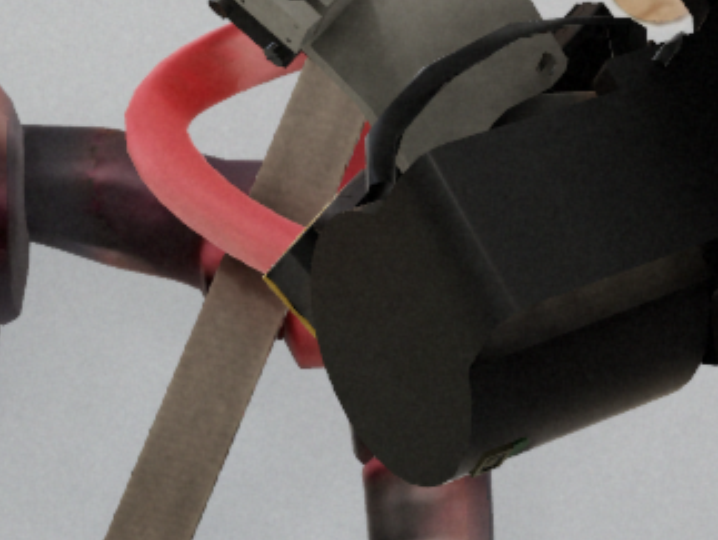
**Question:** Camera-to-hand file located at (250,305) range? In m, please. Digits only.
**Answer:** 0.705

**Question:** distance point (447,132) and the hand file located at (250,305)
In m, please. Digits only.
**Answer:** 0.202

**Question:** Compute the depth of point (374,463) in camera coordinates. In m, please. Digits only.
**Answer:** 0.690

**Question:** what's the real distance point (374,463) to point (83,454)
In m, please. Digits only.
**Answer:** 0.110

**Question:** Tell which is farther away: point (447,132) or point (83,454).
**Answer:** point (83,454)

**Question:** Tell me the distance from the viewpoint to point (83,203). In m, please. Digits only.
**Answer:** 0.722

